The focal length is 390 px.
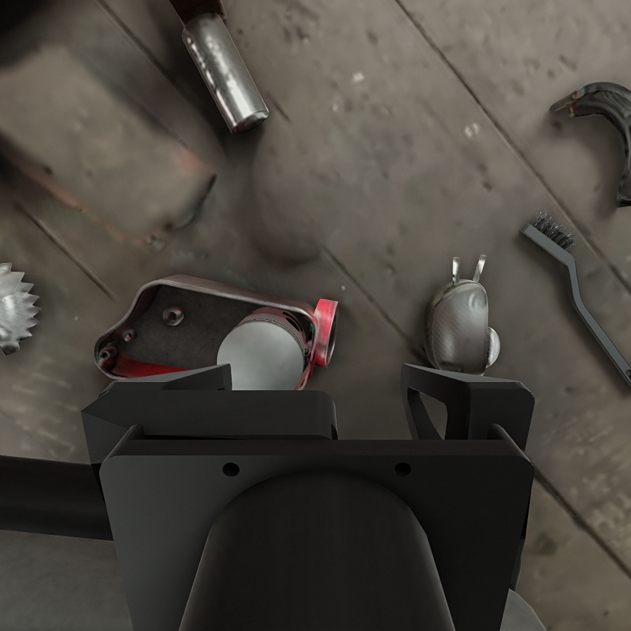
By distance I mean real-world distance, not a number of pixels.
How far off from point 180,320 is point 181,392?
262 millimetres

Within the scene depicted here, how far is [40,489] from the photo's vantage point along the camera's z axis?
30.1cm

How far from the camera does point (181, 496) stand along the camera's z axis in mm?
92

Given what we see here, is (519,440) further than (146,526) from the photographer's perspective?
Yes

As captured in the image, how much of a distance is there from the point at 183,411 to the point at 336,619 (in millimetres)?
66

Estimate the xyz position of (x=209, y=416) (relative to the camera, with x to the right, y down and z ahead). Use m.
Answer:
(-0.029, 0.028, 0.106)

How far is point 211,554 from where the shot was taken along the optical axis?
0.08m

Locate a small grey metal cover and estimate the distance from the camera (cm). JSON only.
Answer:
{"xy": [445, 310], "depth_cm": 33.6}

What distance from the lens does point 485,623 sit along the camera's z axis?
0.11 meters

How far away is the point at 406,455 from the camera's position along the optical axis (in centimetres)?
8.9

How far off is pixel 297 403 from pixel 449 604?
0.07m

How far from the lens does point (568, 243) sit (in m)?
0.34

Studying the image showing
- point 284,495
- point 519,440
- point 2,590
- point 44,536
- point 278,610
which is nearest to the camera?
point 278,610

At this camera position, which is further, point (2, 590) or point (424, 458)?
point (2, 590)

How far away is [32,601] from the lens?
22.4 cm

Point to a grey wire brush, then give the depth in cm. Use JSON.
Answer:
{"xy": [567, 263], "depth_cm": 34.3}

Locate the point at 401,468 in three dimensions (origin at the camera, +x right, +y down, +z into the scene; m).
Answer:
(0.021, 0.037, 0.093)

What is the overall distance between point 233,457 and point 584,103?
387mm

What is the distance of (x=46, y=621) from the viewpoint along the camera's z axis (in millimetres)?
219
